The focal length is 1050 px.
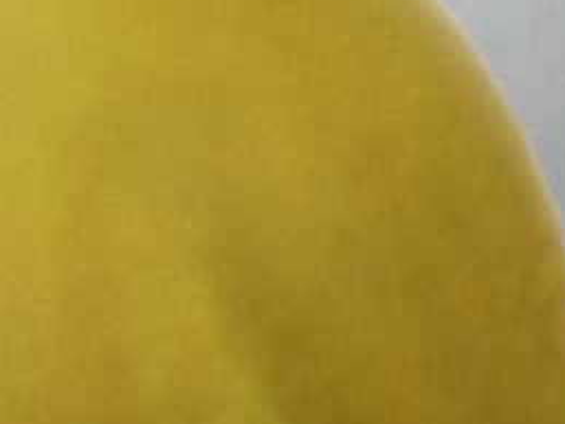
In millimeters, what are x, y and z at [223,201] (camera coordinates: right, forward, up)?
(-3, 54, 1)

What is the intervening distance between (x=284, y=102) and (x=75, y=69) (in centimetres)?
1.2

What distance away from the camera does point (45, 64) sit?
59 millimetres

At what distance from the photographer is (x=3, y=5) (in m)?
0.06

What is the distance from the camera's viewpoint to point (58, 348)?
5.6cm

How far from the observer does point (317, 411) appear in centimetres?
5.3

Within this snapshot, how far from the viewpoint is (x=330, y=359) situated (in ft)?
0.17

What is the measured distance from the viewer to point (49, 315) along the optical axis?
0.06 meters

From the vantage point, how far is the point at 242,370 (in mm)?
53

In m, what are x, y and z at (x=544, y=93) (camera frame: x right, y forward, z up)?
(0.040, 0.164, 0.018)

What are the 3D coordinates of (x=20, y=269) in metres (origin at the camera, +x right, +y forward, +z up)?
(-0.014, 0.058, -0.003)

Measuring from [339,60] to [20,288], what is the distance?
0.071 ft

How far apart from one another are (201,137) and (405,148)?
0.01 m

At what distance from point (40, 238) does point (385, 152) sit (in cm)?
1.9

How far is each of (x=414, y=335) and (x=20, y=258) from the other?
0.02 metres

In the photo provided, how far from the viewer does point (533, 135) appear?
0.17 m

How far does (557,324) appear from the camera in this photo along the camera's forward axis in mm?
60
